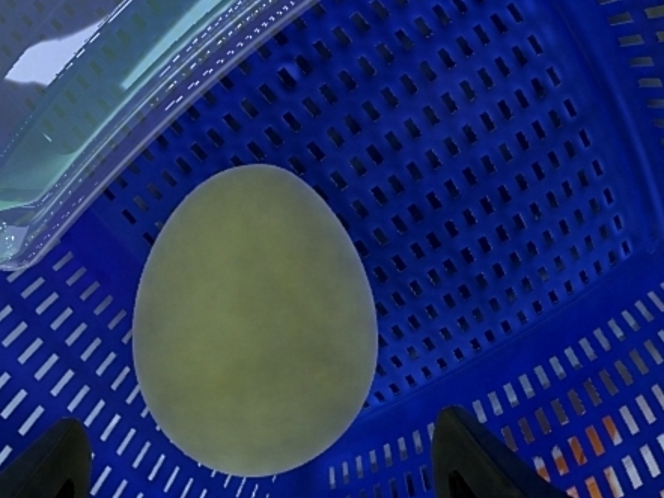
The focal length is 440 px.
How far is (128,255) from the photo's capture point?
157 millimetres

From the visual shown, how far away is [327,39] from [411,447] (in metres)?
0.152

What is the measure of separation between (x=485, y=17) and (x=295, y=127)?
7.3 cm

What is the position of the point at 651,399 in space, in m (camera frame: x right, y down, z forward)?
(0.112, 0.046, 0.118)

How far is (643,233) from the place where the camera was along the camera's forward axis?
0.145 metres

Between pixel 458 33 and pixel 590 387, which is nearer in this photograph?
pixel 458 33

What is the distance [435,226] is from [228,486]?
12.3cm

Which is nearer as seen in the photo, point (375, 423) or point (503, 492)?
point (503, 492)

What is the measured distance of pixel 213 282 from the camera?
0.290 feet

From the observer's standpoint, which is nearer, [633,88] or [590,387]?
[633,88]

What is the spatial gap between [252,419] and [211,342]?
0.78 inches

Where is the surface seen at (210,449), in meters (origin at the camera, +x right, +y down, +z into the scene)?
(-0.028, 0.048, 0.094)

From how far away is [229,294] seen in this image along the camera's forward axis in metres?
0.088

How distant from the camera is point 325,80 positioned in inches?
5.04

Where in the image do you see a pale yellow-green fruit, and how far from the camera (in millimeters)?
(249, 337), 87 millimeters

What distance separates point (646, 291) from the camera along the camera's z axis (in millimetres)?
146

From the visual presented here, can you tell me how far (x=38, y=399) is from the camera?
104 millimetres

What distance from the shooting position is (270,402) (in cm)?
8.9
